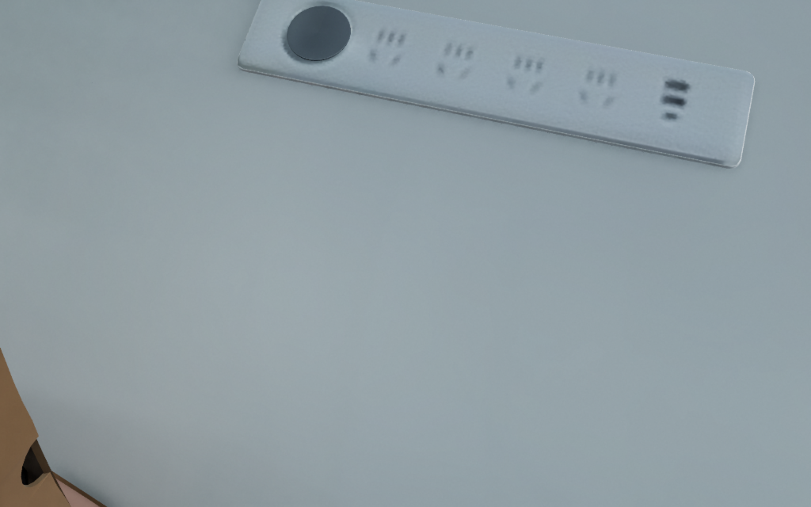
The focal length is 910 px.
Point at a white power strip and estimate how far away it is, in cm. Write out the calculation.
Position in the image: (468, 59)
Edge pixels: (251, 22), (747, 121)
Apparent size = sqrt((747 - 251)**2 + (121 - 22)**2) = 506 px
True size ~ 29.5 cm
Distance from the camera = focal length * true size / apparent size = 910 * 29.5 / 506 = 53.1 cm
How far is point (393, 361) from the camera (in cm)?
47.3
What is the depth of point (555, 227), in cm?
49.2
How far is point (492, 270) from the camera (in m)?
0.486
